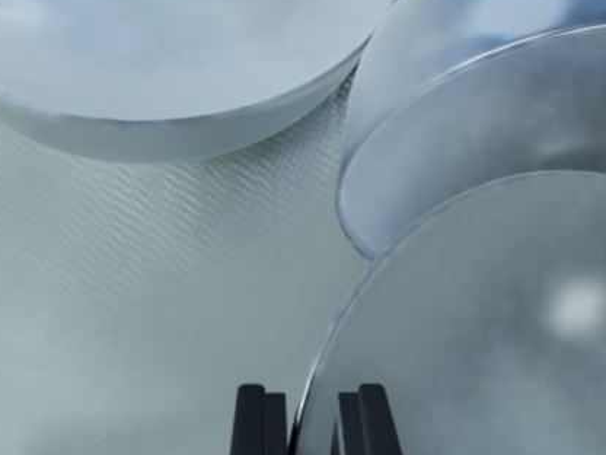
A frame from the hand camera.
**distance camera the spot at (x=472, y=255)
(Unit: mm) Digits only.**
132

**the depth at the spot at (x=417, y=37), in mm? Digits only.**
101

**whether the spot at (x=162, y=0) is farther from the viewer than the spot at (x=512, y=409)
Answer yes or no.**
Yes

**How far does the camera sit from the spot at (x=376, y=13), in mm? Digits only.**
153

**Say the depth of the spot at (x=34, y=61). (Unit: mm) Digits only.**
162

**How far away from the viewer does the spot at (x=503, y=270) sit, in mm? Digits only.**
138

